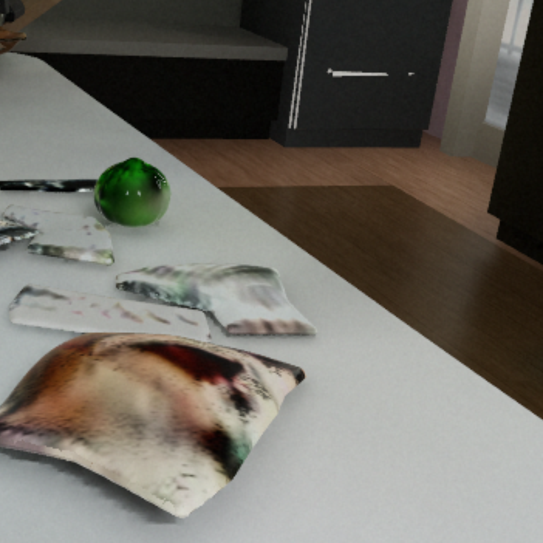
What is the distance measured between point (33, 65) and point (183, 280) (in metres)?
0.917

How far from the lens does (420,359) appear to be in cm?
65.3

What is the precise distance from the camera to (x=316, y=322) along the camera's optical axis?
2.272ft

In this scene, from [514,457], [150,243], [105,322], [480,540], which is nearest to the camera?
[480,540]

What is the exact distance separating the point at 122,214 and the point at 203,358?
29.5 centimetres

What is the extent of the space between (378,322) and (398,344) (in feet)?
0.118

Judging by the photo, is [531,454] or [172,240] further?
[172,240]

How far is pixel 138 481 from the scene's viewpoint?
43.3cm

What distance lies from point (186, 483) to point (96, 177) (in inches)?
23.33

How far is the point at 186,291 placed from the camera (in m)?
0.694

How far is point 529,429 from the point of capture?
1.898 ft

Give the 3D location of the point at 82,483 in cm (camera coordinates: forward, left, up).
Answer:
(46.8, 8.9, -10.0)

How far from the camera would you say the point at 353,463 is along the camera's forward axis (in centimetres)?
51.8

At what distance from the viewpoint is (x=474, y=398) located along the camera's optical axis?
1.996ft

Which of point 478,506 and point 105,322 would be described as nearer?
point 478,506

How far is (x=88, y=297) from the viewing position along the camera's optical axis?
67.1 cm

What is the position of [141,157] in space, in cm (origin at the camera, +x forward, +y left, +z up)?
(107.1, 13.7, 11.9)
